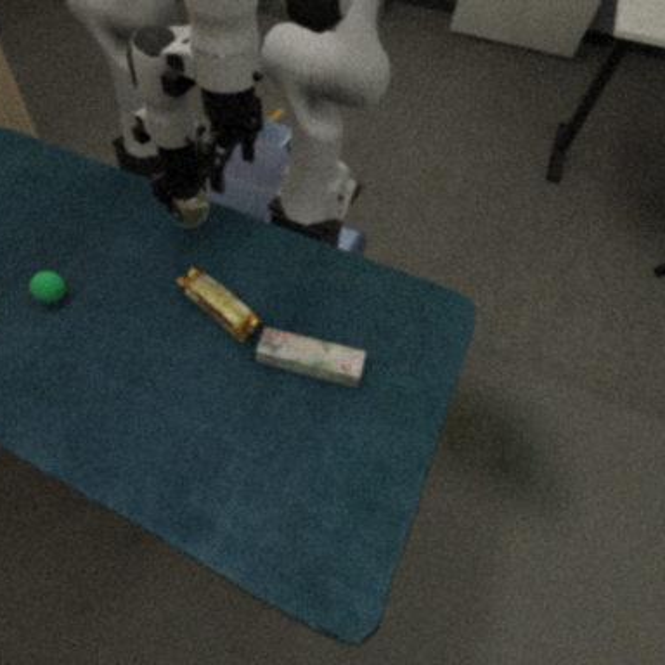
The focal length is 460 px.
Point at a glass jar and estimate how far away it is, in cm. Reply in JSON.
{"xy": [198, 213], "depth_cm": 100.7}
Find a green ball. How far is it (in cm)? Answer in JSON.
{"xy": [45, 291], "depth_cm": 90.7}
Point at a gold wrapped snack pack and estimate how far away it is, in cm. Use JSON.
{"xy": [217, 295], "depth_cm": 94.1}
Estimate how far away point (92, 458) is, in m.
0.764
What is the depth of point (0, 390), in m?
0.830
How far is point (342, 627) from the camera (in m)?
0.638
